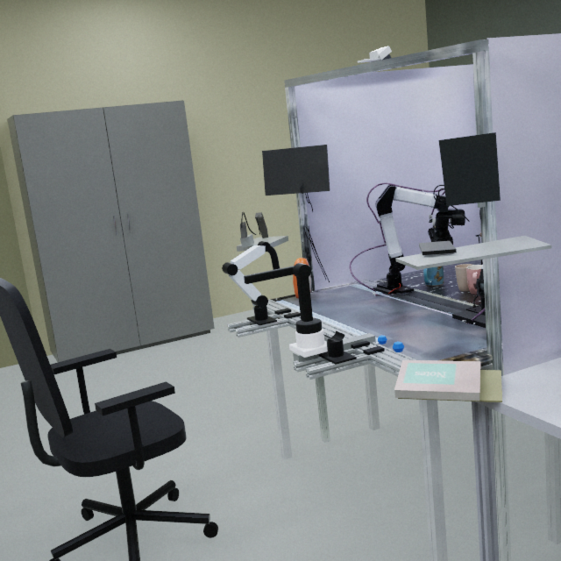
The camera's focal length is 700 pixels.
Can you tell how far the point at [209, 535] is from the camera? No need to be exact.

About 273 cm.

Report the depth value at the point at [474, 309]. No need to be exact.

About 262 cm.

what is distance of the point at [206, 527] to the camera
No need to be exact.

About 272 cm.

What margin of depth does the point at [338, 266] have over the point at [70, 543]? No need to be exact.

About 73 cm.

